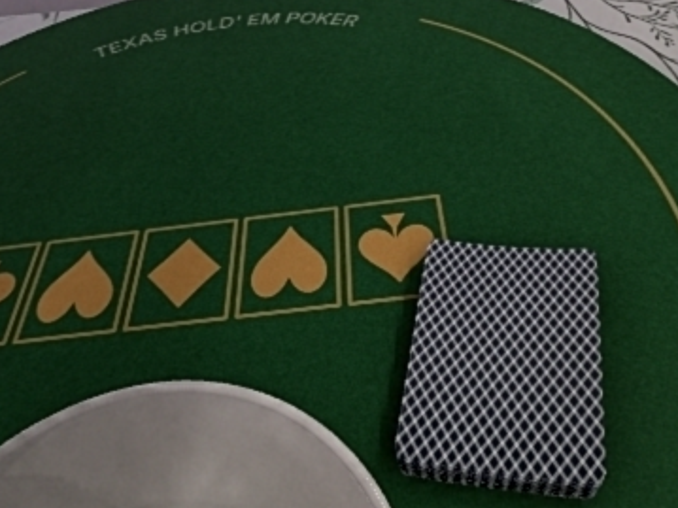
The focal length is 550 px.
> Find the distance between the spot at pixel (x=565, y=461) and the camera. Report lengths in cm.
It's roughly 14.9 cm from the lens.
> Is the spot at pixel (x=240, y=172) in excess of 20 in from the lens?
no
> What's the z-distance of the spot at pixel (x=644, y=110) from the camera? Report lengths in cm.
I'd say 26.0 cm.
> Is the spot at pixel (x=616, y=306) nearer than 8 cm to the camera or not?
no
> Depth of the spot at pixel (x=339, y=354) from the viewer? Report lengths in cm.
It's 20.3 cm away.
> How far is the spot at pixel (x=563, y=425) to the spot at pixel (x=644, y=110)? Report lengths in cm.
About 17.6 cm.
